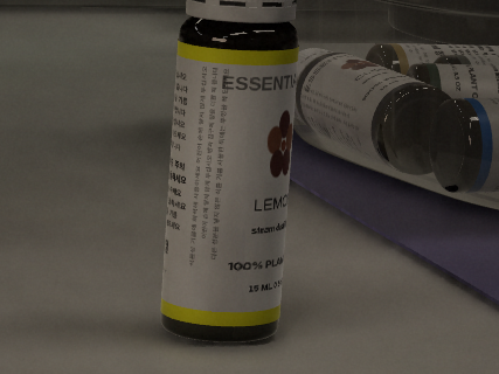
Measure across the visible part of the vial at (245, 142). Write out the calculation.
Physical size ≈ 2.4 cm
Edges: (172, 138), (292, 146)
Apparent size = √((292 - 172)² + (146 - 138)²) = 120 px
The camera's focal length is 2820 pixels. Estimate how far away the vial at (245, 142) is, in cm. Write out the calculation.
Distance from the camera = focal length · physical size / apparent size = 2820 · 2.4 / 120 = 56.4 cm
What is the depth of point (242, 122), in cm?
54.8
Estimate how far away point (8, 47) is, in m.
0.980
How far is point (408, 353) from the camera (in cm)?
55.8
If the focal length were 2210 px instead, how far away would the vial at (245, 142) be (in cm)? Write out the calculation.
Distance from the camera = focal length · physical size / apparent size = 2210 · 2.4 / 120 = 44.2 cm
